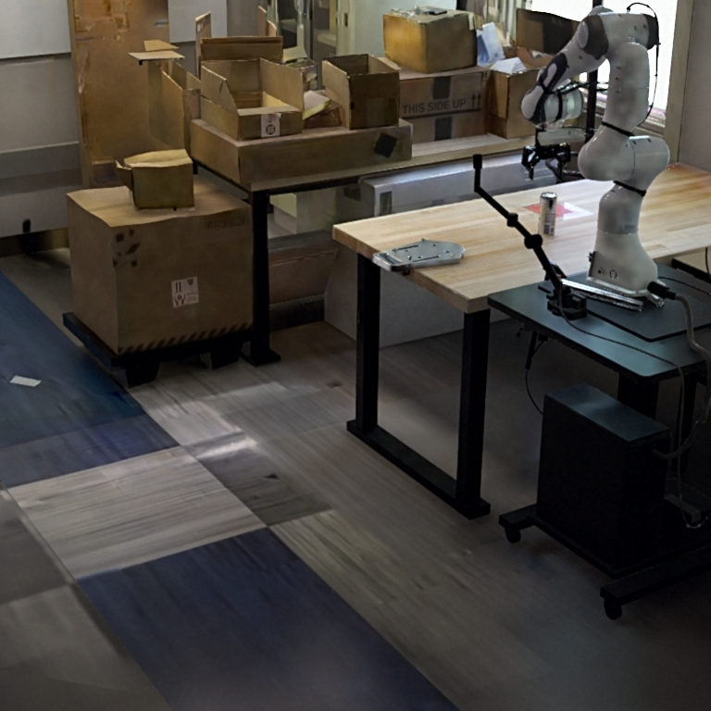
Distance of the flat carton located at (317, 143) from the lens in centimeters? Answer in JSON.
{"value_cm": 503}
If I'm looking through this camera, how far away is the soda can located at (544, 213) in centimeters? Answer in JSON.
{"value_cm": 439}
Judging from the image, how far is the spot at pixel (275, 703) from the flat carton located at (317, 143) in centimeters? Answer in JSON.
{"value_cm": 226}
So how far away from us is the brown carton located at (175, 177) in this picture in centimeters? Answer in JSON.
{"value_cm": 496}
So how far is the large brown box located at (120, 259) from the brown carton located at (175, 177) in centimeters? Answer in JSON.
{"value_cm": 35}
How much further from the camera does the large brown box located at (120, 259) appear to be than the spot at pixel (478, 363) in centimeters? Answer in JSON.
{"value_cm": 78}
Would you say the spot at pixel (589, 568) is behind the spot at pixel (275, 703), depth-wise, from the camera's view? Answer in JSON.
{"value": true}
